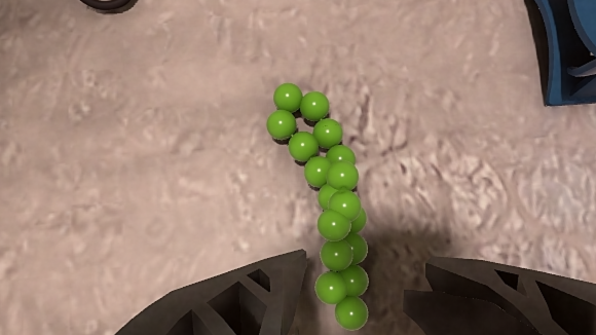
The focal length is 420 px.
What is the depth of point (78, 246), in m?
0.14
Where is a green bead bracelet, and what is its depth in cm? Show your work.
Pixel: (341, 219)
Edges: (293, 84), (365, 323)
Apparent size = sqrt((365 - 293)^2 + (323 - 84)^2) = 250 px
Real size: about 7.7 cm
Depth = focal length * real size / apparent size = 420 * 7.7 / 250 = 12.9 cm
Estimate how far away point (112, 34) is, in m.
0.15
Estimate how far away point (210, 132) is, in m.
0.14
